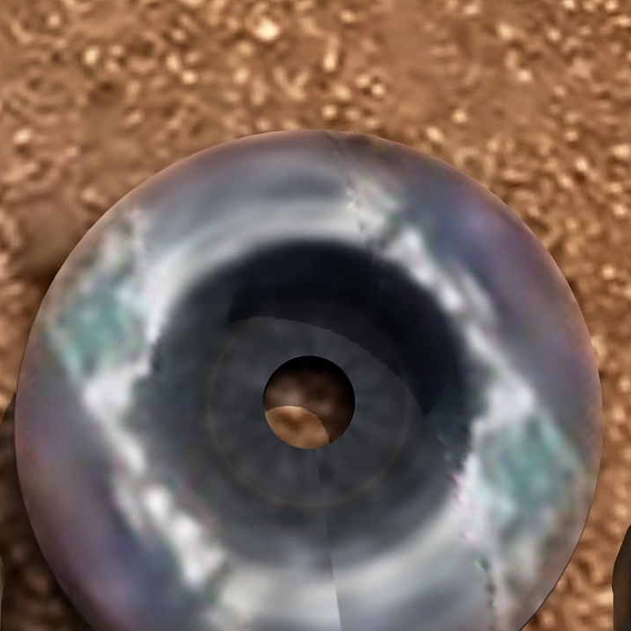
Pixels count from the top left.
The 3D distance between the spot at pixel (592, 610) and the small grinding disc at (459, 443) comes to 37mm.
The distance separating the spot at pixel (519, 393) and the spot at pixel (622, 468) is roughly 27mm.
The spot at pixel (1, 14) lies at a distance from the spot at pixel (584, 374) of about 131mm.
Comparing the spot at pixel (1, 14) with the spot at pixel (519, 393), the nearer to the camera is the spot at pixel (519, 393).
From where the picture was taken, the spot at pixel (328, 360) is about 114mm away.
By my estimate, the small grinding disc at (459, 443) is 106mm from the camera.
The spot at pixel (622, 468) lies at roughly 115mm from the camera.
